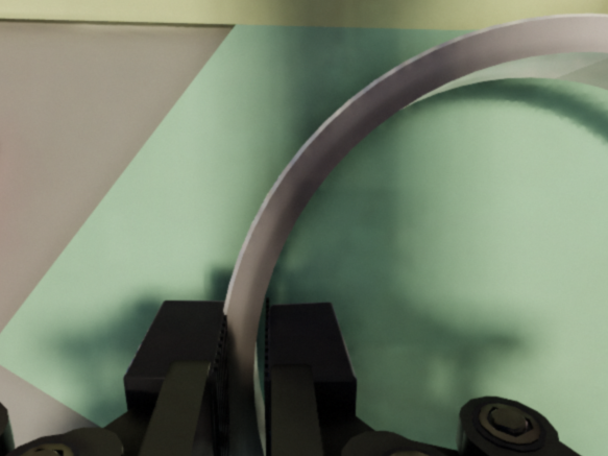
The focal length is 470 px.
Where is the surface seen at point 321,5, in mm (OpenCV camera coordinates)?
(3, -40, 85)

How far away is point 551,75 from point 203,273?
6.3cm

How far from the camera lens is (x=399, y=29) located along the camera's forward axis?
86mm

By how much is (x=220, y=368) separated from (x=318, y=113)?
0.053m

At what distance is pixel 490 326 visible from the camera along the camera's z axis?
3.58 inches

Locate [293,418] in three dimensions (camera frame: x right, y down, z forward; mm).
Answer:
(-1, 16, 40)

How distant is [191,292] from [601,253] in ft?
0.251

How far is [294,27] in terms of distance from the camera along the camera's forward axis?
3.33 inches

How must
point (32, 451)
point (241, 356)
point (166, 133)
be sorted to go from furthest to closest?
point (166, 133) → point (241, 356) → point (32, 451)

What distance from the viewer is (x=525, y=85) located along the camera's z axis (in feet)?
0.290

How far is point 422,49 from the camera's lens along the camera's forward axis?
8.7 cm

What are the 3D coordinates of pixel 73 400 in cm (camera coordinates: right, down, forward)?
(-4.4, 3.2, 8.6)

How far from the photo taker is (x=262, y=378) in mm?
88

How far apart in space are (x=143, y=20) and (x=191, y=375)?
2.63 inches

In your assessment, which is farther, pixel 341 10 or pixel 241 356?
pixel 341 10

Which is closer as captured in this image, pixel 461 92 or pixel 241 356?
pixel 241 356

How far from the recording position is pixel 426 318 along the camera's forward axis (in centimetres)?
9.0

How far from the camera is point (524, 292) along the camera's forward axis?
0.298ft

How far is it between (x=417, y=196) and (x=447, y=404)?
4.0 cm

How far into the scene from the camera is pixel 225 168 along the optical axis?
85 millimetres

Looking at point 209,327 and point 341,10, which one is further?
point 341,10

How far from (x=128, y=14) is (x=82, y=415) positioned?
0.075m

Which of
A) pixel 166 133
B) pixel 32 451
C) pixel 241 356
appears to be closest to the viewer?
pixel 32 451
